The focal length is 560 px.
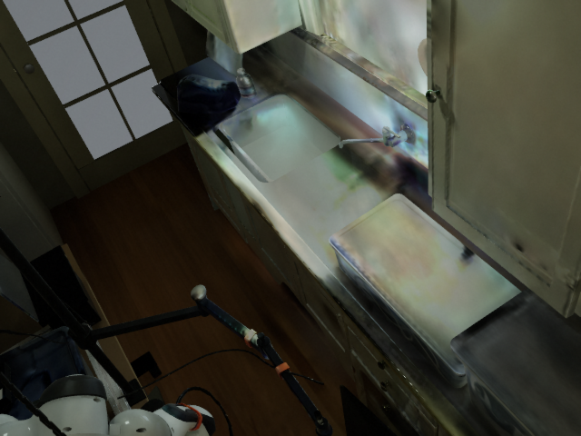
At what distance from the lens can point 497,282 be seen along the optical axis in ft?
4.892

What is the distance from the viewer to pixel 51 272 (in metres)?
1.768

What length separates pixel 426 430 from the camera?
1708 mm

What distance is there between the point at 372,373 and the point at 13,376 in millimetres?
1135

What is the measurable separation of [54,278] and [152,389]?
3.475 ft

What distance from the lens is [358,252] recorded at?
1.647 meters

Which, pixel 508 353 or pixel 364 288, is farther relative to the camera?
pixel 364 288

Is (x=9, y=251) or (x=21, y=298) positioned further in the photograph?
(x=21, y=298)

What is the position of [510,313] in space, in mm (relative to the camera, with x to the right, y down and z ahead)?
(503, 219, 1275)

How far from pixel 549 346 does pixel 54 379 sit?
122.3 centimetres

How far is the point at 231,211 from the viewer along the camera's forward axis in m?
2.892

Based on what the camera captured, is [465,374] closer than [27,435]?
No

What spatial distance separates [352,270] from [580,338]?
2.099 feet

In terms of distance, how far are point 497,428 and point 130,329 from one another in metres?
0.917

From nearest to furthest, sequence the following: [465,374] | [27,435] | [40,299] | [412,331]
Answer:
[27,435]
[465,374]
[412,331]
[40,299]

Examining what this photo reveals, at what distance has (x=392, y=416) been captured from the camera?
1.961 metres

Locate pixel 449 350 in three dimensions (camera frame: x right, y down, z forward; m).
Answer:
(0.397, 0.329, 1.389)

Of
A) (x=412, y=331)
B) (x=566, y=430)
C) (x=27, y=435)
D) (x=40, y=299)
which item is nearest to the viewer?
(x=27, y=435)

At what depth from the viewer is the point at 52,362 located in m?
1.506

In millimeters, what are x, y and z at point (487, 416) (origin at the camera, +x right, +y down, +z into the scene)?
(475, 477, 1341)

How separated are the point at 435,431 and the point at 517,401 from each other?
0.563 metres

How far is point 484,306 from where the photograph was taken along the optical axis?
1.451 metres

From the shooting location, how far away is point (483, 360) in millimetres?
1209
